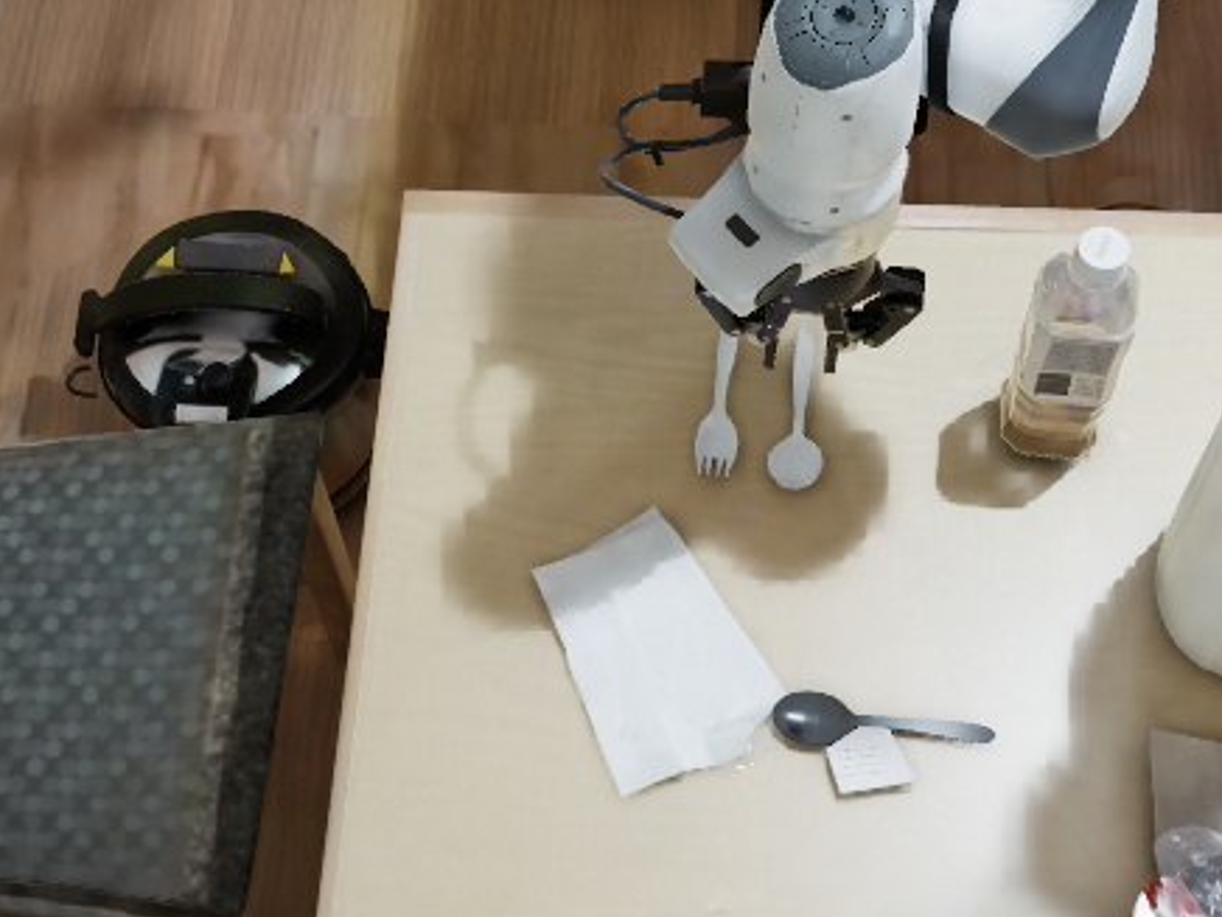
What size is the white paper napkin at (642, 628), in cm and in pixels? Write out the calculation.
True span ≈ 16.8 cm
Edge pixels: (595, 541), (714, 763)
Apparent span = √((714 − 595)² + (763 − 541)²) = 252 px
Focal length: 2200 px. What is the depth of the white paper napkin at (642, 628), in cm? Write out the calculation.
Depth = focal length × true span ÷ apparent span = 2200 × 16.8 ÷ 252 = 146.7 cm
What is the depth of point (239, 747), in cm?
172.1
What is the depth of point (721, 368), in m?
1.507
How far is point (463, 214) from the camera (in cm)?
159.7
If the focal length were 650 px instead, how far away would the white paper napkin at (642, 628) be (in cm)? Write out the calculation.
Depth = focal length × true span ÷ apparent span = 650 × 16.8 ÷ 252 = 43.3 cm
